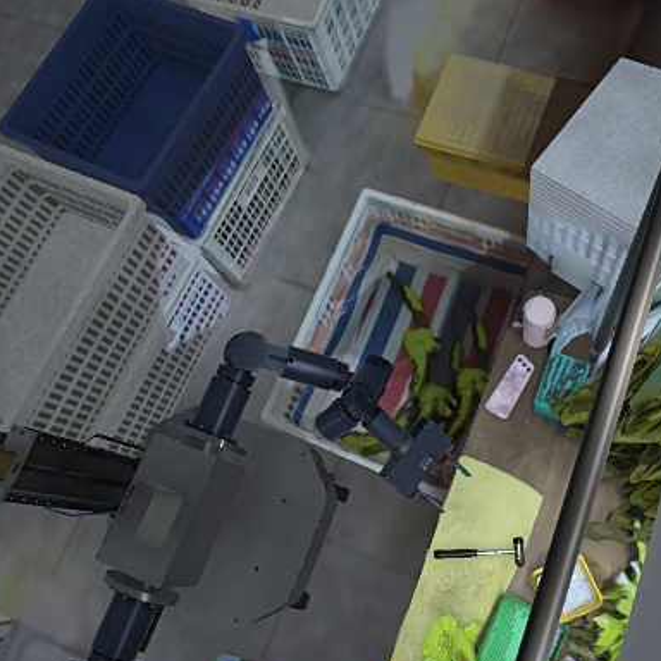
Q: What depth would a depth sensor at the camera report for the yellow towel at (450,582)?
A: 1.68 m
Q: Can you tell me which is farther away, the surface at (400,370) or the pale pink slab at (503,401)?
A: the surface at (400,370)
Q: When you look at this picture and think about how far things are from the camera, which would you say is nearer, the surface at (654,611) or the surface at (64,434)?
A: the surface at (654,611)
